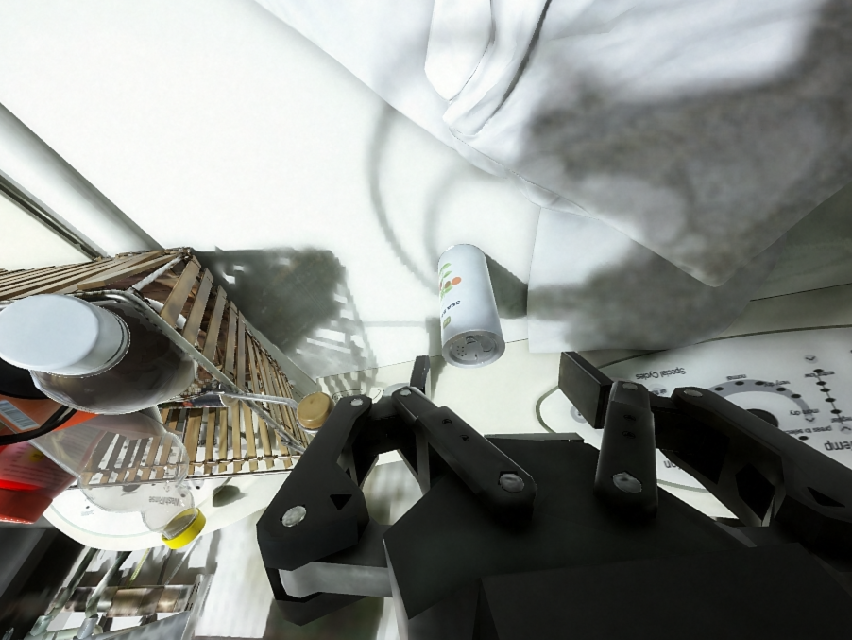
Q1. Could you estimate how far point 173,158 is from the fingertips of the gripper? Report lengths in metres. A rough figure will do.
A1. 0.23 m.

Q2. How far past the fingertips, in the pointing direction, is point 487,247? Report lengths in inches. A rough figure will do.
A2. 4 in.

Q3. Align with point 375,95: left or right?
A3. Left.

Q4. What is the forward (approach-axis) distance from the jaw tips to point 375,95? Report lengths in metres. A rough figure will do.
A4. 0.03 m.

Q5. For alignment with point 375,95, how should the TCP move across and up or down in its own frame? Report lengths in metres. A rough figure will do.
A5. 0.07 m left, then 0.14 m up.

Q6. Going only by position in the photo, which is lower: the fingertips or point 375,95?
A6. The fingertips.

